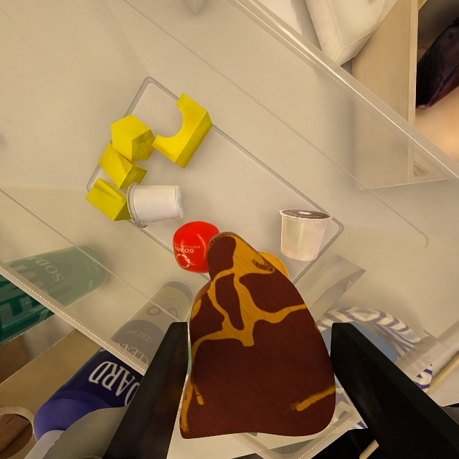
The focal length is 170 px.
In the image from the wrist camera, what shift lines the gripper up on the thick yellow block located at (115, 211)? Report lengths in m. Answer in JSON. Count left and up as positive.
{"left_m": 0.137, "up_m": 0.053}

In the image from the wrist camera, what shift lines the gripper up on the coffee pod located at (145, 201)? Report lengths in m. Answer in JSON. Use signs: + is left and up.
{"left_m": 0.096, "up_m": 0.063}

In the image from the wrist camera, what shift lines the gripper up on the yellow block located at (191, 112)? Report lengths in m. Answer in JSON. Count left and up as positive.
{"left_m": 0.049, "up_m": 0.148}

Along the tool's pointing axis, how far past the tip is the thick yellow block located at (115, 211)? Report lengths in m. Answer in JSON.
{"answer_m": 0.114}

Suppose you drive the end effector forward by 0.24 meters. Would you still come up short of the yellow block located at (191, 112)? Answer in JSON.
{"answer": false}

